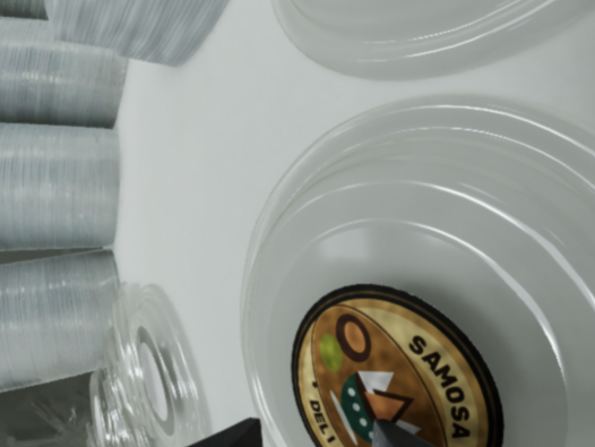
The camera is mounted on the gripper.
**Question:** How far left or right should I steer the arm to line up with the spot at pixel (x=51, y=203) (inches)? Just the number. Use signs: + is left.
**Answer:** 11.3

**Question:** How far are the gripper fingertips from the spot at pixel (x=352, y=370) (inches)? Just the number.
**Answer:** 0.8

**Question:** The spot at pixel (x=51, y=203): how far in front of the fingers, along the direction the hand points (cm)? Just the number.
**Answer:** 21.7

